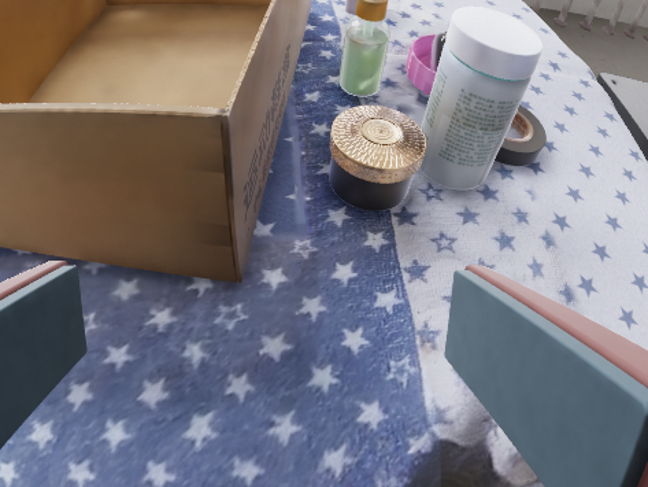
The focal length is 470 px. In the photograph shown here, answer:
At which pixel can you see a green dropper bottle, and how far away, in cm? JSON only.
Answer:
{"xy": [355, 81], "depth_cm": 31.6}

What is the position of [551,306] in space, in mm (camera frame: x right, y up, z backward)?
(35, -9, -67)

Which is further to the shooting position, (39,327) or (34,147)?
(34,147)

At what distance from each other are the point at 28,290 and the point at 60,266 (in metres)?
0.018

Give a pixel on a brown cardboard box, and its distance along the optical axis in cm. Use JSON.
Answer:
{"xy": [84, 152], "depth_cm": 16.2}

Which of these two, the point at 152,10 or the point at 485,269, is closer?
the point at 485,269

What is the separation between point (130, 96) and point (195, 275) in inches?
6.46

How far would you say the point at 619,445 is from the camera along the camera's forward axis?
4.0cm

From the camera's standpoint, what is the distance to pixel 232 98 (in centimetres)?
15.1

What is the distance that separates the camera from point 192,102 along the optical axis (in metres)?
0.308

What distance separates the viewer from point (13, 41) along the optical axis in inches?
10.67

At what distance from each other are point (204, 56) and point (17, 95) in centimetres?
14.7

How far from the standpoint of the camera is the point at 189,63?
336 millimetres

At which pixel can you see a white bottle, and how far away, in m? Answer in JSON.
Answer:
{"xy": [463, 114], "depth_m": 0.237}

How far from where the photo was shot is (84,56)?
0.341m

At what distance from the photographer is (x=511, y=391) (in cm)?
6.7

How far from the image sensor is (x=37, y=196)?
7.35 inches

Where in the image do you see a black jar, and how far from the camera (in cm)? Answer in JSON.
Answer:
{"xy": [352, 188], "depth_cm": 25.5}

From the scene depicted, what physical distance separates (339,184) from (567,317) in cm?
20.6

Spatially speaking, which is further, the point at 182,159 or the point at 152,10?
the point at 152,10

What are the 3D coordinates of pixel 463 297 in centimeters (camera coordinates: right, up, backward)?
(2.7, -1.0, -8.9)
